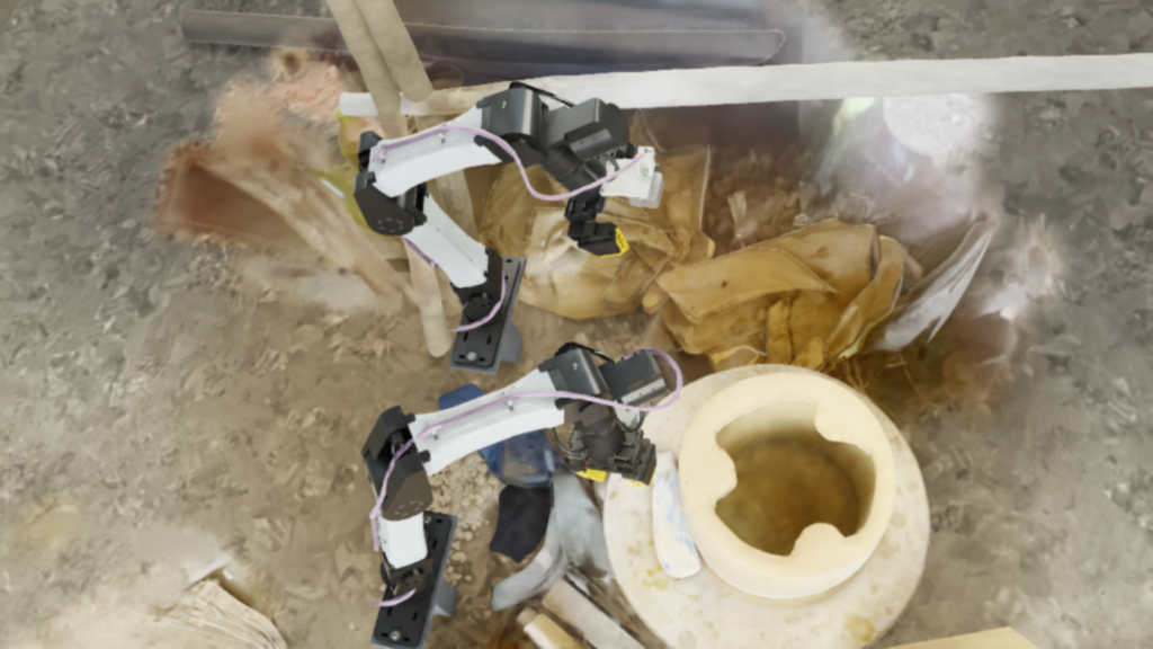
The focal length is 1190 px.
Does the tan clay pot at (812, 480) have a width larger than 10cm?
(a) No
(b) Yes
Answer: b
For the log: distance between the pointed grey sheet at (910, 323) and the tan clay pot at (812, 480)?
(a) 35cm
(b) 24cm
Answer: a
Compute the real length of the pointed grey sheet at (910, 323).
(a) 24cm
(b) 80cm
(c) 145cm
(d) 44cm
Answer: a
